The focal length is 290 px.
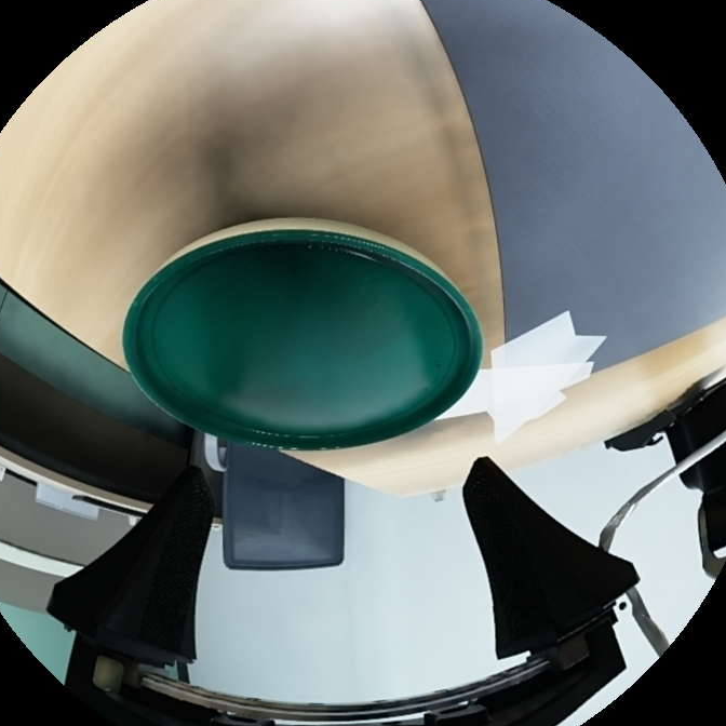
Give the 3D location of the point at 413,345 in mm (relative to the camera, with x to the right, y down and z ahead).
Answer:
(11, -4, 63)

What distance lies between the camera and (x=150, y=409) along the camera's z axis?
1.29m

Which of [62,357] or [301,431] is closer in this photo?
[301,431]

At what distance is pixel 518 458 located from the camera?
0.655 feet

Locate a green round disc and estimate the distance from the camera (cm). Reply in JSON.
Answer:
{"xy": [228, 361], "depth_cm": 6.1}

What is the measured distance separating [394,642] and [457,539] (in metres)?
0.48

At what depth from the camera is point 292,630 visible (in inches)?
32.42

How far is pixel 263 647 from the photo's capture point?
779 millimetres

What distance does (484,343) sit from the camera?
70 millimetres

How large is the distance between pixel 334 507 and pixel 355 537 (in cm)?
16.6

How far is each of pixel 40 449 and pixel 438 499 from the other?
1419mm

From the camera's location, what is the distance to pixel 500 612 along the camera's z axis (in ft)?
0.21

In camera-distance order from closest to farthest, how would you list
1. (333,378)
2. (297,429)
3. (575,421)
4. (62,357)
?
(333,378)
(297,429)
(575,421)
(62,357)

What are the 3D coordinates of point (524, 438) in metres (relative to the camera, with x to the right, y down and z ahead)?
(0.097, 0.044, 0.151)

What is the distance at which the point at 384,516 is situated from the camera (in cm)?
103.6

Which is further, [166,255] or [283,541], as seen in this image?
[283,541]

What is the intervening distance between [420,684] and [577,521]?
0.86 metres

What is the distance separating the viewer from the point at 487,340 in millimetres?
70
